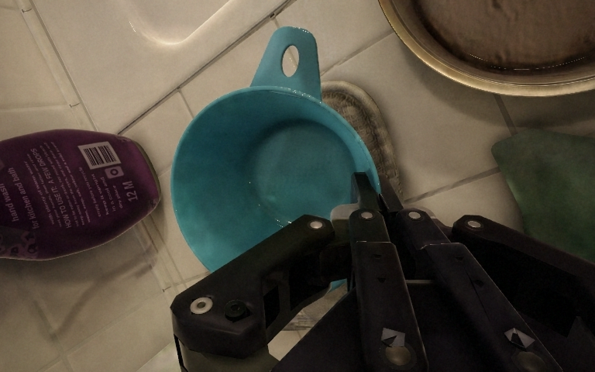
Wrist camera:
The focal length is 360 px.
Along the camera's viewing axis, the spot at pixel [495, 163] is 23.3 cm out.
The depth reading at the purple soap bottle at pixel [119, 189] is 32.6 cm.
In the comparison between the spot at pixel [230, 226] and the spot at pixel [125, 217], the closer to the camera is the spot at pixel [230, 226].
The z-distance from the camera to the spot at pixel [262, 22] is 27.9 cm.
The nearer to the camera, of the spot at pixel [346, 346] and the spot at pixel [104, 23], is the spot at pixel [346, 346].
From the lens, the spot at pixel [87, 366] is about 31.4 cm away.
